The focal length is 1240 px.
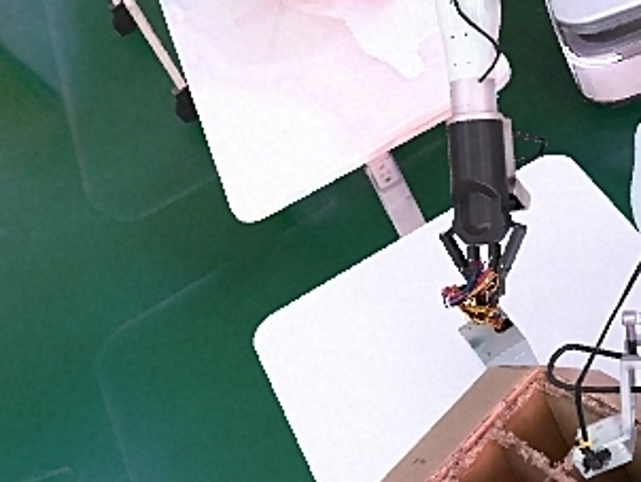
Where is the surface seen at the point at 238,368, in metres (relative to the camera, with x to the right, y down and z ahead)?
(-0.184, 0.288, 2.806)

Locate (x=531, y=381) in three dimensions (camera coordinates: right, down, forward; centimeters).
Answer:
(23.7, 15.7, 137.5)

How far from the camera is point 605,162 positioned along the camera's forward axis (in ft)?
9.12

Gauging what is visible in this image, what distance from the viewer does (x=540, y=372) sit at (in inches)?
54.31

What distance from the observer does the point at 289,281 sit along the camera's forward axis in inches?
115.59

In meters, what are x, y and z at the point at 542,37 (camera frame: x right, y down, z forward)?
(0.566, -0.519, 3.179)

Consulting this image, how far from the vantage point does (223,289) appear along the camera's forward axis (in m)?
3.01

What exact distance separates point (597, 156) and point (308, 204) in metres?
0.73

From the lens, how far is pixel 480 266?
59.47 inches

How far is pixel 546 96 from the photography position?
118.69 inches

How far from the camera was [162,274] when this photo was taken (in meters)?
3.14

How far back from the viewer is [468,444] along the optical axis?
1.34 m

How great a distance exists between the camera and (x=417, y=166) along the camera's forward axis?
3032 millimetres
